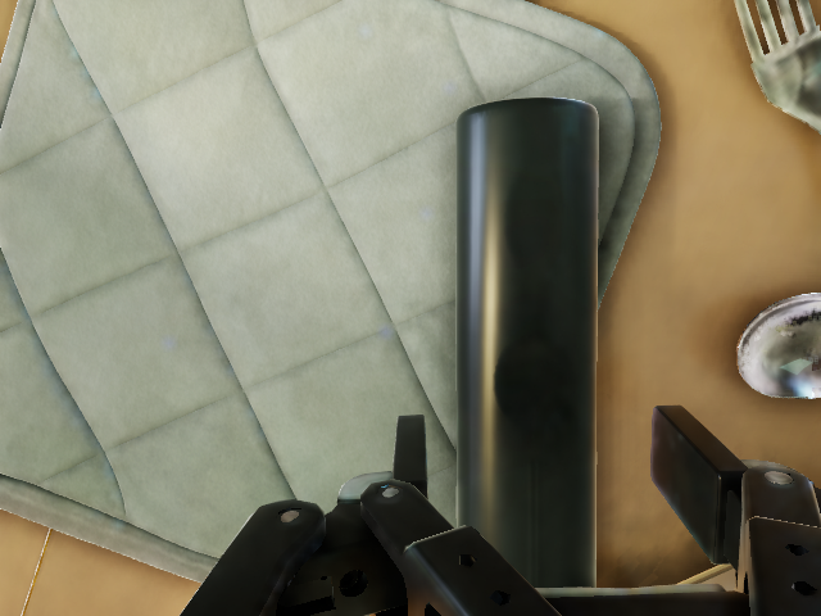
So is the spot at (114, 69) left of the fingers, or right of them?
A) left
B) right

A

How far is the fork beyond where the jaws currently end, along the gripper axis?
A) 3 inches
B) 2 inches
C) 6 inches

B

How far is the spot at (114, 69) beyond where the jaws currently end, along the gripper axis? Roughly is fine.

2 inches.

State the lateral offset of the fork with respect to the gripper tips.
A) 3 inches left
B) 3 inches right

B

I'm teleoperating. How do I nudge the gripper in its own frame to get to the spot at (770, 77)?
A) 3 inches left, 4 inches down and 2 inches forward
B) 3 inches right, 4 inches down and 2 inches forward
C) 3 inches right, 4 inches up and 2 inches forward
D) 3 inches left, 4 inches up and 2 inches forward

C

